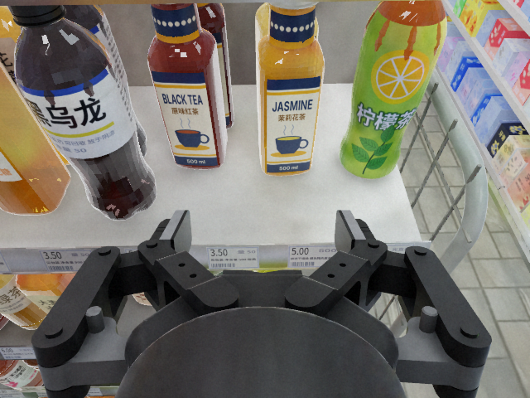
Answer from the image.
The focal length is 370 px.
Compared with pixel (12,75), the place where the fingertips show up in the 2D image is lower.
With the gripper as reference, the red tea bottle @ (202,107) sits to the left.
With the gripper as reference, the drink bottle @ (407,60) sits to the right.
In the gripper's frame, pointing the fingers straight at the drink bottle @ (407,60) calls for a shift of 11.2 cm right and 8.3 cm up.
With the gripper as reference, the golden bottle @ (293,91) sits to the right.
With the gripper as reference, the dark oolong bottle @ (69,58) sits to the left.
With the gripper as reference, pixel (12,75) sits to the left.
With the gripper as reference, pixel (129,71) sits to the left.
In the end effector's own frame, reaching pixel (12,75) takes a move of 22.1 cm left, 7.0 cm up and 15.2 cm forward.
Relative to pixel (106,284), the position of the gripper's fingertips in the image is higher.
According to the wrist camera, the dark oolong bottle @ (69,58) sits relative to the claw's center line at 8.6 cm up.
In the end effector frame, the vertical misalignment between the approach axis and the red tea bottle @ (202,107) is 4.2 cm up.
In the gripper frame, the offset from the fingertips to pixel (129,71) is 18.1 cm left, 6.4 cm up and 33.6 cm forward.
